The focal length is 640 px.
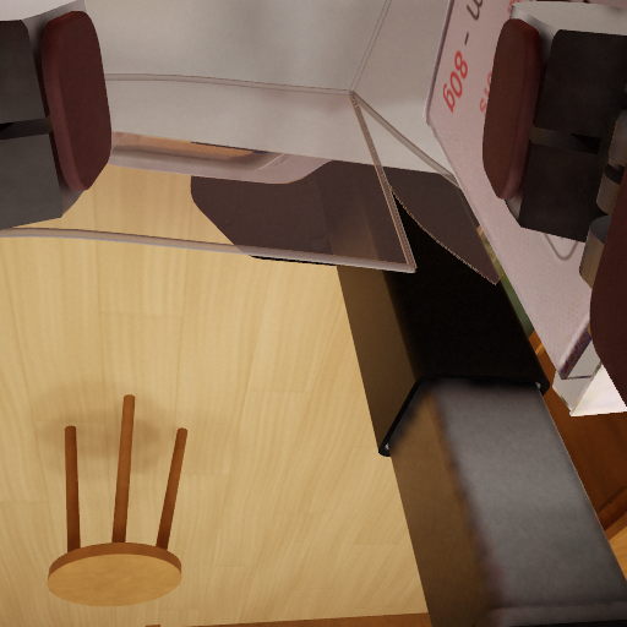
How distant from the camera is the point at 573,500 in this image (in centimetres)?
53.6

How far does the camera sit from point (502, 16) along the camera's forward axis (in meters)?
0.175

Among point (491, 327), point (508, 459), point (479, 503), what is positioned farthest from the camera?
point (491, 327)

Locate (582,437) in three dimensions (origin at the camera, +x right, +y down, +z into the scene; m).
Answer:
(0.443, 0.205, 1.061)

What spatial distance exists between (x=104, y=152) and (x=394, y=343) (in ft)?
1.747

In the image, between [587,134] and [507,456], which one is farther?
[507,456]

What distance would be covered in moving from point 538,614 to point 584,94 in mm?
434

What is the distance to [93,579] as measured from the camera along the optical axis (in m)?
1.568

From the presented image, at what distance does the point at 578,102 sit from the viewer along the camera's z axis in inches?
4.00

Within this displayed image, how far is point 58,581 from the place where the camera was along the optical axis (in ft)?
5.075

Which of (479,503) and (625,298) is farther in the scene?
(479,503)

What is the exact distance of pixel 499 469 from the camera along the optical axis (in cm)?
54.0

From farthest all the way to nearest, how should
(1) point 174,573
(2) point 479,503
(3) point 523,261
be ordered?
(1) point 174,573
(2) point 479,503
(3) point 523,261

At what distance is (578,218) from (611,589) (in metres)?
0.473

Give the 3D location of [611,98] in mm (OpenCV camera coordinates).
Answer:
(46, -33, 99)

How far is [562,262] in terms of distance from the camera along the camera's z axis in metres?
0.159

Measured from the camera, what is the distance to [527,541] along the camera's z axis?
1.631ft

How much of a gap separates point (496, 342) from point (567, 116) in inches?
21.91

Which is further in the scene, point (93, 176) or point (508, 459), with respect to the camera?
point (508, 459)

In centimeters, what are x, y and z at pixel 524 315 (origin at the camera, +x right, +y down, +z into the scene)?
(42.1, 0.4, 128.3)

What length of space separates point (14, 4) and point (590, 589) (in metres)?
0.520

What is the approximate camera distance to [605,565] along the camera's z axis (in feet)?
1.637

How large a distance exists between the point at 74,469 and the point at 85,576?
315 mm
